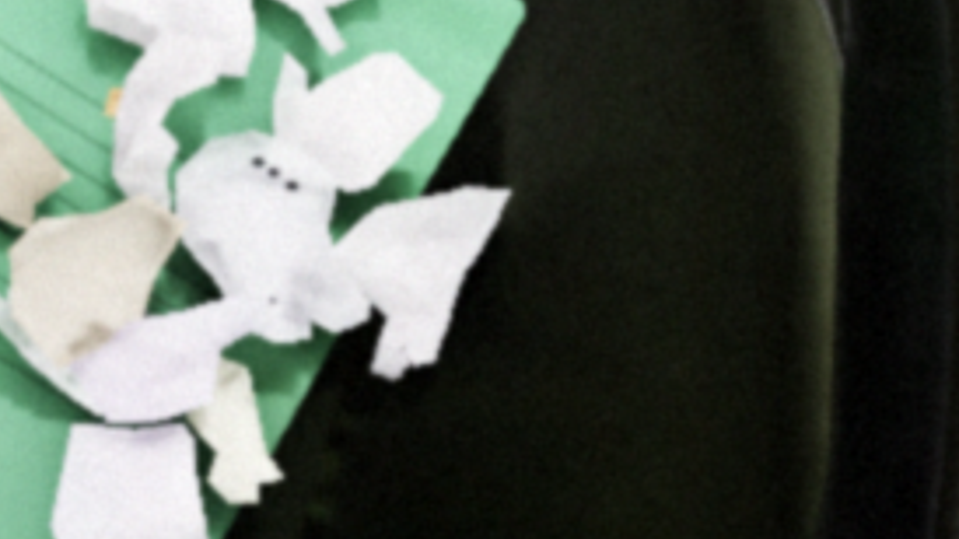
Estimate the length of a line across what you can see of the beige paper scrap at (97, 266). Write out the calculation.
Physical span ≈ 4.5 cm
Edge pixels: (54, 217), (142, 318)
Span in the image = √((142 - 54)² + (318 - 217)²) = 134 px
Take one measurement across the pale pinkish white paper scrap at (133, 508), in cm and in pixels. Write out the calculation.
Physical span ≈ 4.9 cm
Edge pixels: (53, 522), (199, 498)
Span in the image = √((199 - 53)² + (522 - 498)²) = 148 px
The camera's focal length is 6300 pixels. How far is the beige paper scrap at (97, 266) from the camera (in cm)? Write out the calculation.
Distance = focal length · physical span / span in the image = 6300 · 4.5 / 134 = 211.6 cm
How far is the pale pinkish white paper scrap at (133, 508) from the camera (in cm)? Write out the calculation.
Distance = focal length · physical span / span in the image = 6300 · 4.9 / 148 = 208.6 cm
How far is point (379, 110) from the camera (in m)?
2.15
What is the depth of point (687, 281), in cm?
218.8
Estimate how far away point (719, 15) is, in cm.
222.9
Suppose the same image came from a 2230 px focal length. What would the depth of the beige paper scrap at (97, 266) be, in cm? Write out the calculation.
Distance = focal length · physical span / span in the image = 2230 · 4.5 / 134 = 74.9 cm
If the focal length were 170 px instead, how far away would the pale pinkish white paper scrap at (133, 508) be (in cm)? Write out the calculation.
Distance = focal length · physical span / span in the image = 170 · 4.9 / 148 = 5.6 cm
